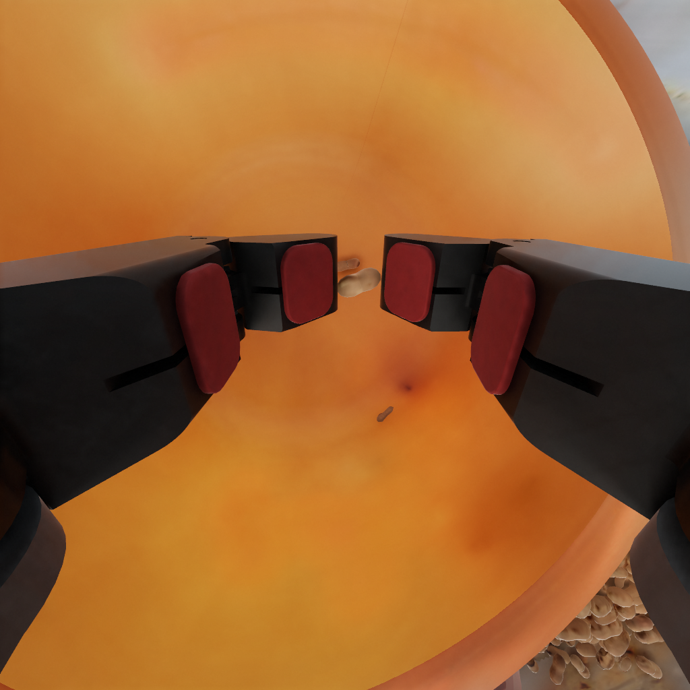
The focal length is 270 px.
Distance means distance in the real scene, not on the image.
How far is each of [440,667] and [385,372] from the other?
9.47 inches

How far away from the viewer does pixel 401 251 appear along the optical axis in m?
0.12

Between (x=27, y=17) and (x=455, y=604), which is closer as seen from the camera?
(x=455, y=604)

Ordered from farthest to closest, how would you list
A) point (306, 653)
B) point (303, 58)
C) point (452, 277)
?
1. point (303, 58)
2. point (306, 653)
3. point (452, 277)

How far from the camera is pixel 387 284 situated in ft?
0.45

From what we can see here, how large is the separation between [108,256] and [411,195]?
33.1 cm

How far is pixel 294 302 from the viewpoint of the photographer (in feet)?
0.39

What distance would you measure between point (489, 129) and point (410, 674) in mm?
366

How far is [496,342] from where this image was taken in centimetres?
7.6

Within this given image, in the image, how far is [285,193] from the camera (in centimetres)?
34.1

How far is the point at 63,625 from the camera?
4.94 inches

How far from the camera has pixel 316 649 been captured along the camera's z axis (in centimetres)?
14.0

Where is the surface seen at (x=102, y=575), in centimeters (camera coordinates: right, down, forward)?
(-13.1, 12.5, 14.8)

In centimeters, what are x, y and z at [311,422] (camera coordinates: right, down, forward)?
(-4.0, 9.4, 33.1)

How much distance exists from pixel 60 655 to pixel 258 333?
265 mm

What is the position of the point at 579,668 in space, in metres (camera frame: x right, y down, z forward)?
(0.281, 0.387, 0.328)

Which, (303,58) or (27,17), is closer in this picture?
(27,17)

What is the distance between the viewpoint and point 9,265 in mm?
55

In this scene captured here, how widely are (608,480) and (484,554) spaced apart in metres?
0.14

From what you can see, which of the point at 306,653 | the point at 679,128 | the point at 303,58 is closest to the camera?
the point at 306,653

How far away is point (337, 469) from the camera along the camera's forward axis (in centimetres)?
27.6

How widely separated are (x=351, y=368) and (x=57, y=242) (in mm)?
292
